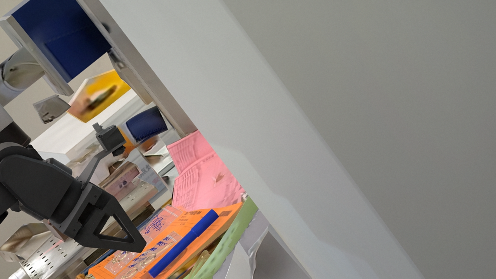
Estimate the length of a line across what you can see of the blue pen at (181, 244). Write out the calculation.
True size ≈ 11.0 cm
Opposite edges: (150, 275), (215, 212)
Size in the image = √((215 − 150)² + (275 − 212)²) = 91 px
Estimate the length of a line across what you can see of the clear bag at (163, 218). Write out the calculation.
True size ≈ 5.7 cm
Opposite edges: (145, 235), (175, 207)
Size in the image = √((175 − 145)² + (235 − 207)²) = 41 px
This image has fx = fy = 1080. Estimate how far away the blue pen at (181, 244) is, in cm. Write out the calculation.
Depth = focal length × true size / size in the image = 1080 × 11.0 / 91 = 130.5 cm
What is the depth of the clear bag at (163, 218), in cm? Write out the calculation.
Depth = focal length × true size / size in the image = 1080 × 5.7 / 41 = 150.1 cm
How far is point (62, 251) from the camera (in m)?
1.575
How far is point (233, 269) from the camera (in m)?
1.129
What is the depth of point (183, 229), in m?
1.400
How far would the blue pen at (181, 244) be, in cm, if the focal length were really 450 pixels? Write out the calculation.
Depth = focal length × true size / size in the image = 450 × 11.0 / 91 = 54.4 cm
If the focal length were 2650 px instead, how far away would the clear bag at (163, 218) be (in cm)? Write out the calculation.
Depth = focal length × true size / size in the image = 2650 × 5.7 / 41 = 368.4 cm
